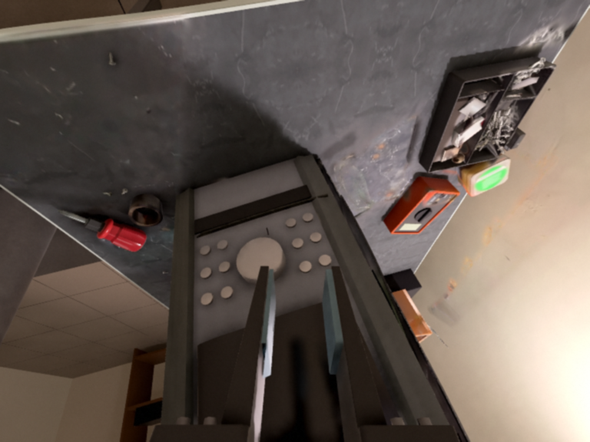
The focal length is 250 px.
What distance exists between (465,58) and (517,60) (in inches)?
2.84

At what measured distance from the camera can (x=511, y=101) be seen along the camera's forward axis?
32.7 cm

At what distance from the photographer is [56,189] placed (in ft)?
0.88

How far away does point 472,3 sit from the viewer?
23.0cm

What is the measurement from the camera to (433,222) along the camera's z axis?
1.737 ft

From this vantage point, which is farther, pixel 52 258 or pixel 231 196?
pixel 52 258

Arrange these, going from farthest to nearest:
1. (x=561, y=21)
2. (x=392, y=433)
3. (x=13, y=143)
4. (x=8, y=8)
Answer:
(x=8, y=8) → (x=561, y=21) → (x=13, y=143) → (x=392, y=433)

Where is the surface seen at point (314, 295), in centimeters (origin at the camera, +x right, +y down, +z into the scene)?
(1.6, 6.1, 20.1)

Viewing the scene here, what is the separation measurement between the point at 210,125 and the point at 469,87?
0.30 m

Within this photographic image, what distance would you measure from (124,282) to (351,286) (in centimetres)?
190.7

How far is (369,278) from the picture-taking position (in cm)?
20.2

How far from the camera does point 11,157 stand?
234 mm

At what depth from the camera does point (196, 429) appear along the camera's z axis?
69 millimetres

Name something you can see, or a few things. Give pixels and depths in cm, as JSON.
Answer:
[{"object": "orange meter", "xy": [434, 202], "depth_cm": 41.1}, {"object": "small brown tape roll", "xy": [140, 201], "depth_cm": 29.0}, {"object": "red handled screwdriver", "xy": [131, 234], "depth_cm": 31.8}]

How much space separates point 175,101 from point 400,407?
0.981ft

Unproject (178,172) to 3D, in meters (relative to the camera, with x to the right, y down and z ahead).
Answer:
(-0.137, -0.057, 0.289)

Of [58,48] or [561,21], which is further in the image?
[561,21]

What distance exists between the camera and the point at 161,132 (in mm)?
250
